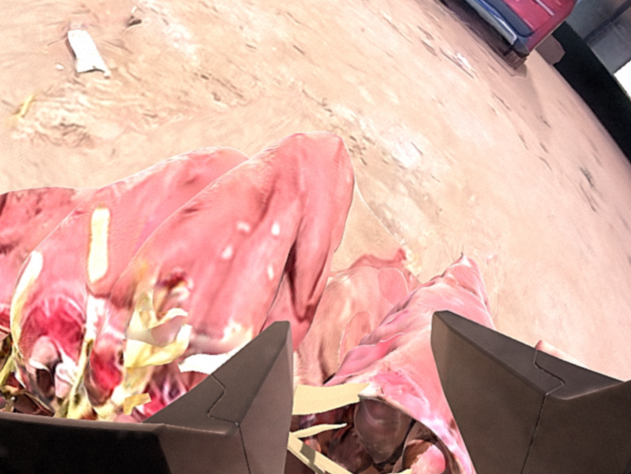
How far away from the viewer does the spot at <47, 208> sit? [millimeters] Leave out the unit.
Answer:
443
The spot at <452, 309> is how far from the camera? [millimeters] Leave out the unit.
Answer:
286
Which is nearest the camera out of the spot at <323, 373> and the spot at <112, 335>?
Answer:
spot at <112, 335>
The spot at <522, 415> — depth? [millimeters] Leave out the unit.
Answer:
62
